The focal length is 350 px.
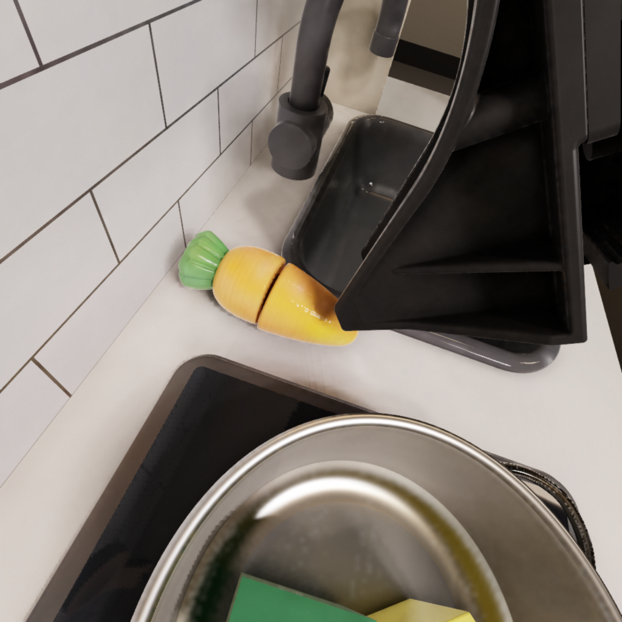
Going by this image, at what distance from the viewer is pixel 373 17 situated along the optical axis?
0.29 m

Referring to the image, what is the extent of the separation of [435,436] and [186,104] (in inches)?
6.73

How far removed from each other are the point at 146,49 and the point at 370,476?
0.18 metres

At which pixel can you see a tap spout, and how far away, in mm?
[308,80], 218 mm

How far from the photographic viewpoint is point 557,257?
8.8 cm

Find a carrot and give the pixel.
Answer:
(306, 311)

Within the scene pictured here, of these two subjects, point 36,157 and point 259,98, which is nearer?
point 36,157

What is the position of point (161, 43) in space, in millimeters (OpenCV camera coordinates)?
(-56, -100, 130)

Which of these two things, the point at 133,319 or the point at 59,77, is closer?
the point at 59,77

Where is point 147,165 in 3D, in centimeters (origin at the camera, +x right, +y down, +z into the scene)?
(-6.9, -6.1, 14.7)

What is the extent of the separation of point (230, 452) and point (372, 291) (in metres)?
0.09

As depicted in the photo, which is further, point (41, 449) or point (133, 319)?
point (133, 319)

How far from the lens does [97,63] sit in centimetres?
10.7

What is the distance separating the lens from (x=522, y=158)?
90 mm

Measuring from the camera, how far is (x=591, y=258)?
4.29 inches

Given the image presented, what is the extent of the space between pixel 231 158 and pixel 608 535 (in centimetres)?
28.0

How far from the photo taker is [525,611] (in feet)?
0.37

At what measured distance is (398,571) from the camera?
0.425 ft

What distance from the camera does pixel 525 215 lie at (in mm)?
97
